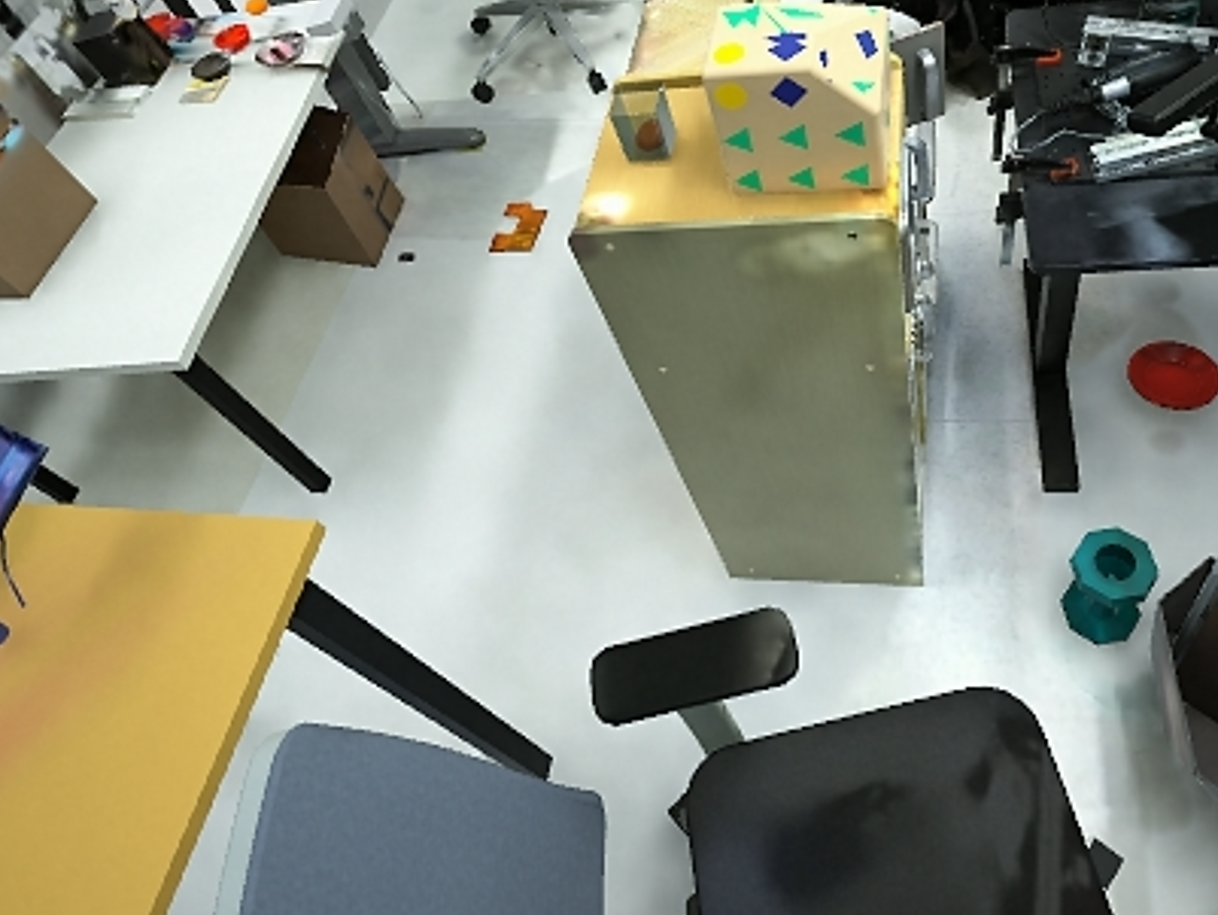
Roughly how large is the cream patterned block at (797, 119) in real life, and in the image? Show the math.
Physical size ≈ 20.5 cm
Opposite edges: (797, 3), (797, 194)
Apparent size = 194 - 3 = 191 px
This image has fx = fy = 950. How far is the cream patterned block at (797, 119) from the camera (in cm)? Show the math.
Distance from the camera = focal length × physical size / apparent size = 950 × 20.5 / 191 = 102.0 cm
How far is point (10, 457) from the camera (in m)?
1.03
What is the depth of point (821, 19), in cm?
100.5
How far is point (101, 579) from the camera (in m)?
1.08
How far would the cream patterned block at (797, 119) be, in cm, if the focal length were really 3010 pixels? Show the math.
Distance from the camera = focal length × physical size / apparent size = 3010 × 20.5 / 191 = 323.1 cm
